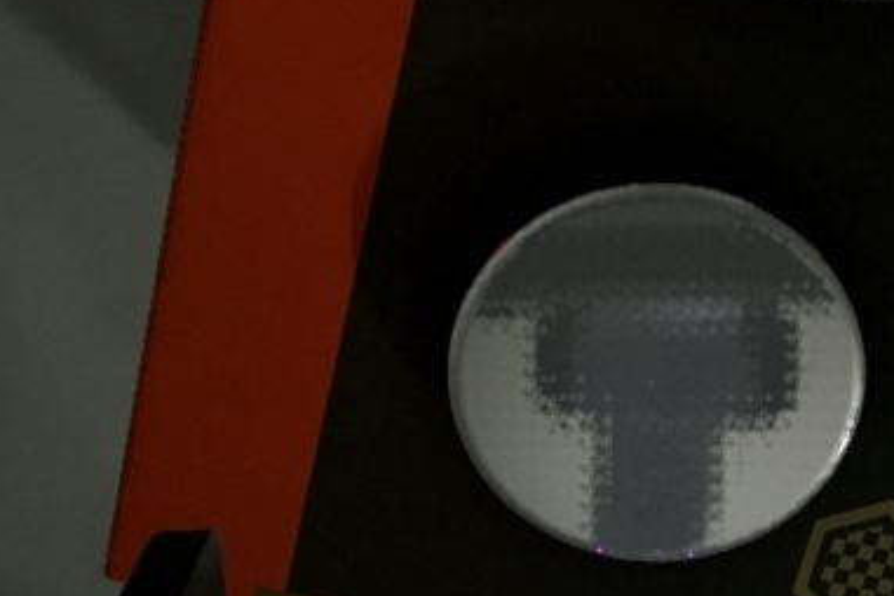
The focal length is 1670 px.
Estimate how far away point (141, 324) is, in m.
0.407
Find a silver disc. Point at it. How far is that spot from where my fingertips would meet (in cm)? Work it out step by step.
Where the fingertips would meet: pixel (652, 545), depth: about 17.9 cm
Silver disc: pixel (723, 313), depth: about 24.8 cm
Ahead = object depth - fingertip depth = 24.8 - 17.9 = 6.9 cm
Right of the fingertips: about 1.0 cm
Down from the fingertips: about -2.0 cm
Distance = sqrt(ahead^2 + right^2 + down^2) = sqrt(6.9^2 + 1.0^2 + (-2.0)^2) = 7.3 cm
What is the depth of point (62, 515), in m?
0.424
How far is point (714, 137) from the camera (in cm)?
25.5
